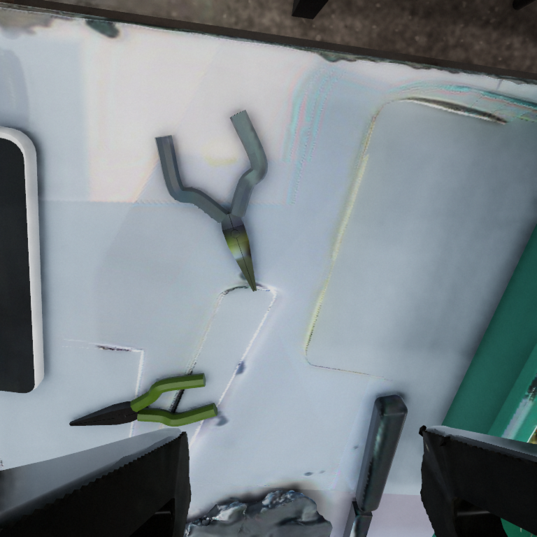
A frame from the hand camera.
Query: What's the distance between the gripper's fingertips and the grey handled pliers at column 238, row 247?
1. 16.5 centimeters 2. 11.6 centimeters
Result: 1
Query: Along the approach vector, what's the offset from the TCP to the green handled pliers at column 177, row 383?
1. 12.0 centimeters 2. 19.0 centimeters
Result: 2
Query: Looking at the image, how far left or right of the fingertips is the green handled pliers at column 177, row 383?
1. left: 6.9 centimeters 2. right: 6.9 centimeters
Result: 1
